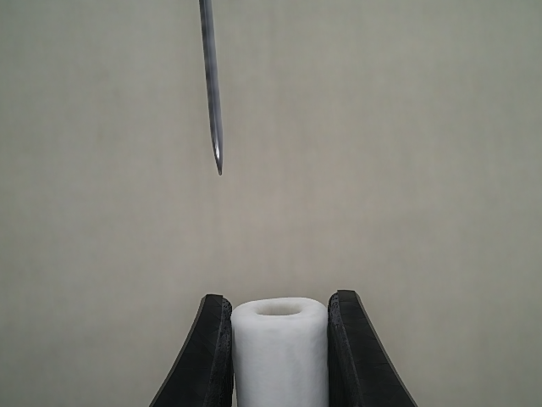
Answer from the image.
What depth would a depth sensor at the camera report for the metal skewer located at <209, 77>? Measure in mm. 124
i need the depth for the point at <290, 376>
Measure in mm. 119
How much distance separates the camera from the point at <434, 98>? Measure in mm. 175
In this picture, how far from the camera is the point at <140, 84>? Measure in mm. 175
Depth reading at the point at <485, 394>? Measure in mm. 177
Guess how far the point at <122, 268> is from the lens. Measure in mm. 176
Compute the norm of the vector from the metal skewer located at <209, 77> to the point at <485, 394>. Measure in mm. 120
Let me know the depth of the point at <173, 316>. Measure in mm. 176
